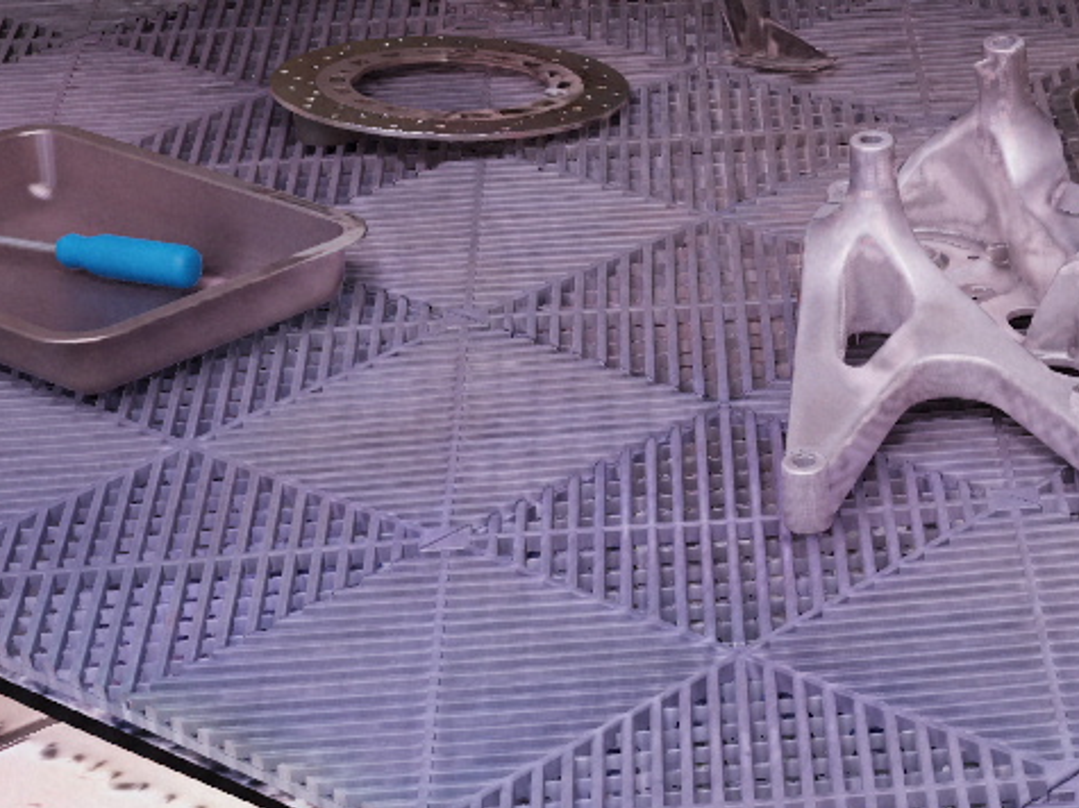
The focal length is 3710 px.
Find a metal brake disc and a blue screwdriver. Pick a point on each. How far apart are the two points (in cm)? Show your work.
Metal brake disc: at (321, 80), depth ≈ 237.3 cm
Blue screwdriver: at (169, 264), depth ≈ 210.7 cm
Difference in the image plane ≈ 15.0 cm
Depth difference = 237.3 - 210.7 = 26.6 cm
Total distance = sqrt(difference in the image plane^2 + depth difference^2) = sqrt(15.0^2 + 26.6^2) = 30.5 cm
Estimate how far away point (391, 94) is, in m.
2.429
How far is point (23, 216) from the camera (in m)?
2.233
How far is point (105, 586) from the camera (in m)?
1.799
